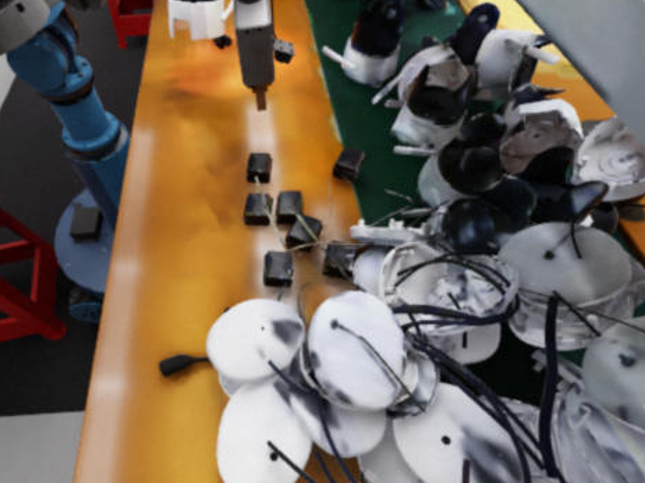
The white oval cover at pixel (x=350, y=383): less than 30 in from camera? Yes.
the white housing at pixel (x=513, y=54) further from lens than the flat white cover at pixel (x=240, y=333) Yes.
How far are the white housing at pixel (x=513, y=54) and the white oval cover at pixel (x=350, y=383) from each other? 27 in.
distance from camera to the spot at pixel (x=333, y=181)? 27 in.
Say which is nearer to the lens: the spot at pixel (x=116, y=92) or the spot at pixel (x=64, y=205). The spot at pixel (x=64, y=205).
